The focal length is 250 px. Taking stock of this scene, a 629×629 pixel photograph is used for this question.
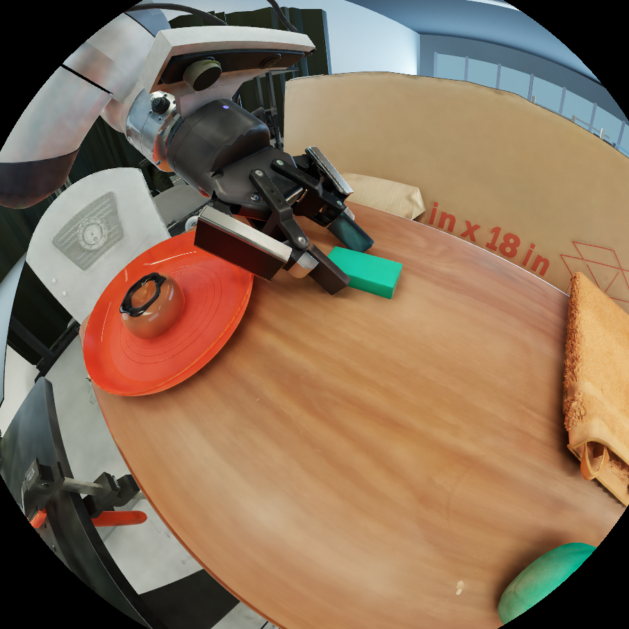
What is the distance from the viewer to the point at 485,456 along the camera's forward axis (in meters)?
0.102

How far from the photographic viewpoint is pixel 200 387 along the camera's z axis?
15.1 centimetres

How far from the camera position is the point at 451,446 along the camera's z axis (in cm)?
11.1

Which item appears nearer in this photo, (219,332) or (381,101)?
(219,332)

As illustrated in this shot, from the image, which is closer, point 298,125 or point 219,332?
point 219,332

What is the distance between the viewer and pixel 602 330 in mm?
99

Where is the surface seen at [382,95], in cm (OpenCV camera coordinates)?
(7.4, -24.7, 19.6)

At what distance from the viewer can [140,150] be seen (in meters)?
0.138

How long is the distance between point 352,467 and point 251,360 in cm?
9.3

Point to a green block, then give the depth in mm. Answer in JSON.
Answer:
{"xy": [370, 274], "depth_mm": 180}

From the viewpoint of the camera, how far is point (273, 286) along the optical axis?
0.665 ft

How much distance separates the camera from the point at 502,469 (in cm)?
9.4

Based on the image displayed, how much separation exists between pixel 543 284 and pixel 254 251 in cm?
26.7

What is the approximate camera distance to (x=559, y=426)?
97 mm

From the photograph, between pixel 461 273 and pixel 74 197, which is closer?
pixel 461 273

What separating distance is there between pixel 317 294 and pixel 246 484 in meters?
0.141

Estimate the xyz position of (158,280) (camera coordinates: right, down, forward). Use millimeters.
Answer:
(-129, -28, 177)

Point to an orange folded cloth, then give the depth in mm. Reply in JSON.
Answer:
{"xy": [596, 355], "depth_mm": 90}

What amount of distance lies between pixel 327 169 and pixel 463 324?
167 millimetres
